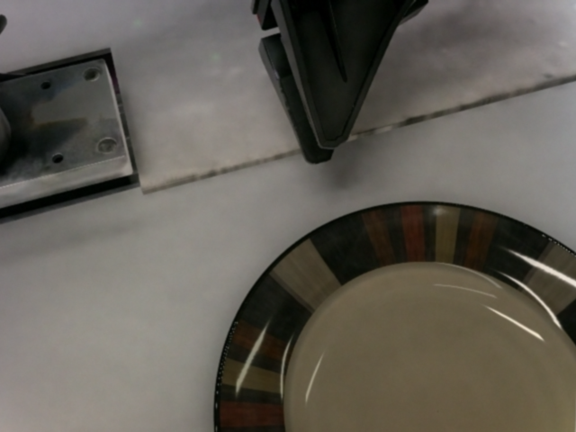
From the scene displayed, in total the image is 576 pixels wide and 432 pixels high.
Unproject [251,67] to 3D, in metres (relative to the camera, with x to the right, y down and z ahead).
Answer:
(-0.026, -0.105, 0.438)

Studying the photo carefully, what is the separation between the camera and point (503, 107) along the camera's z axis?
426 mm

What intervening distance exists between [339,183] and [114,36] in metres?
0.206

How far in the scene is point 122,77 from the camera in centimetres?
43.5

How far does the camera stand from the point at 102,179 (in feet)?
1.246

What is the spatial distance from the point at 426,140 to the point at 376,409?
7.18 inches

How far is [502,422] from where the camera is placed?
31.6 centimetres

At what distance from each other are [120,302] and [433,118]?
0.237m

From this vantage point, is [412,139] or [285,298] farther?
[412,139]

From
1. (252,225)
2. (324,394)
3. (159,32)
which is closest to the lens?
(324,394)

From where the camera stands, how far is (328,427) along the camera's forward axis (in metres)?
0.315

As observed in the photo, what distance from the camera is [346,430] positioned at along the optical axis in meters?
0.315

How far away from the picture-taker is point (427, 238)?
35.3 centimetres

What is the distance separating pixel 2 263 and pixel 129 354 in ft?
0.335

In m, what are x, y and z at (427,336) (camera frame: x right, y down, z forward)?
(0.076, 0.066, 0.339)

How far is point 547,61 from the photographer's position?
0.438 metres

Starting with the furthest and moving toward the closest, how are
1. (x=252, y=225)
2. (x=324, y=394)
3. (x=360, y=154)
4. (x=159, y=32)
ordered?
(x=159, y=32)
(x=360, y=154)
(x=252, y=225)
(x=324, y=394)

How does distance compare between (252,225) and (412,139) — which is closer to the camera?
(252,225)

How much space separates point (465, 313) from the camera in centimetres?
34.5

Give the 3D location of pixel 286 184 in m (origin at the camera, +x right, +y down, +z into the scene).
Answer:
(-0.001, -0.020, 0.397)

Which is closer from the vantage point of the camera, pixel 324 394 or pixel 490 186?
pixel 324 394

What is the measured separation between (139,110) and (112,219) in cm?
8.3

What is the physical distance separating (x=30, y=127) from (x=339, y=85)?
197 millimetres
